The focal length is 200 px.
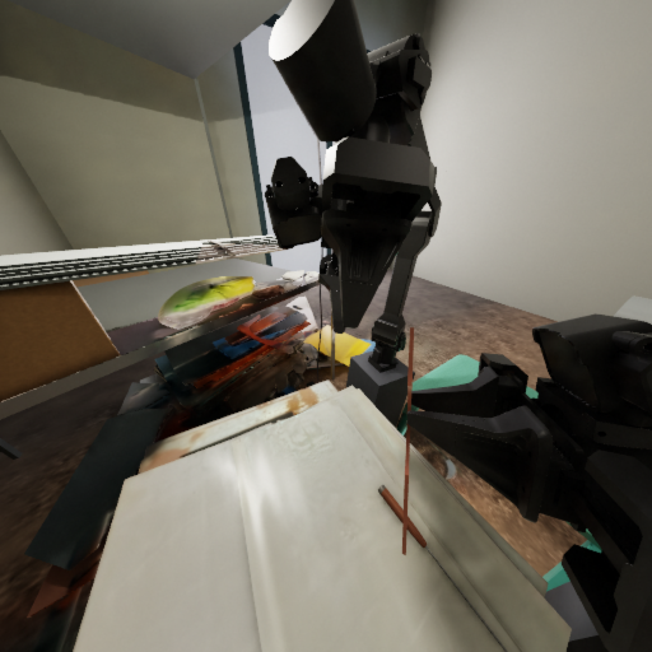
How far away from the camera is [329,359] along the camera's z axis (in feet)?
3.714

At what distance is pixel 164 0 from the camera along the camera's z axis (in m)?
0.510

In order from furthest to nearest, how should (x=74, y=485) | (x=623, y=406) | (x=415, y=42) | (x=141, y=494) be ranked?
(x=74, y=485) > (x=141, y=494) > (x=415, y=42) > (x=623, y=406)

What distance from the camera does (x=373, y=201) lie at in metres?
0.124

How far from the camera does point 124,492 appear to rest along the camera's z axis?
26.6 centimetres

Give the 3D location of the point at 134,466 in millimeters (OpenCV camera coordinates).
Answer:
(-482, 354, 494)

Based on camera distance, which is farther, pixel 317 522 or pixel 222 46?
pixel 222 46

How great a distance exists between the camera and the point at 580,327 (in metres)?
0.120

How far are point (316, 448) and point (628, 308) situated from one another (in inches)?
68.52

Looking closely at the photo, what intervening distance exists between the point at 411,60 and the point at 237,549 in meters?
0.503

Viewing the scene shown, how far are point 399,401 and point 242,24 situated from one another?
4.013 ft

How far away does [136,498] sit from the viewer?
0.855ft

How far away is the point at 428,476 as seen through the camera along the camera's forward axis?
30.8 centimetres

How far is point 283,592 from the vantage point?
0.200 meters

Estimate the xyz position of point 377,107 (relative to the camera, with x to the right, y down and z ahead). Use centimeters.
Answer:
(5.1, -21.5, 19.4)

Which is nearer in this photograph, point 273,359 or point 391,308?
point 391,308

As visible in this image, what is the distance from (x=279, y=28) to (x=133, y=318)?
633 millimetres
